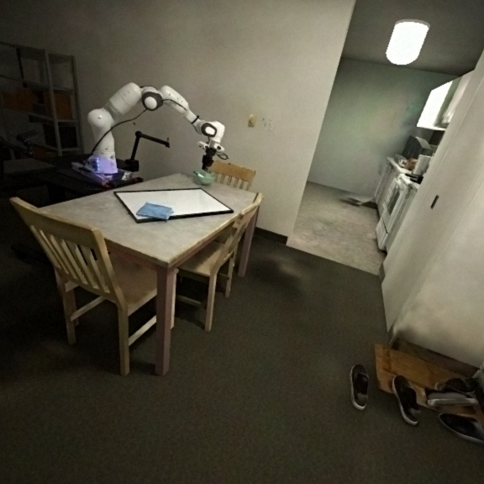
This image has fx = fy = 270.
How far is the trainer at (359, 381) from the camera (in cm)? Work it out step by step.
Real size ≈ 26.8 cm
Edge pixels: (359, 364), (359, 409)
Size in the image = 409 - 364 = 45 px
Depth = focal length × real size / size in the image = 270 × 26.8 / 45 = 160.8 cm
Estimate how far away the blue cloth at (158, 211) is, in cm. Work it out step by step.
Real size ≈ 15.8 cm
Edge pixels: (140, 208), (171, 214)
Size in the image = √((171 - 140)² + (214 - 208)²) = 32 px
Depth = focal length × real size / size in the image = 270 × 15.8 / 32 = 133.3 cm
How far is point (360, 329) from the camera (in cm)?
205.8
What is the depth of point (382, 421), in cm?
144.1
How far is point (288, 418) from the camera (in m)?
1.37
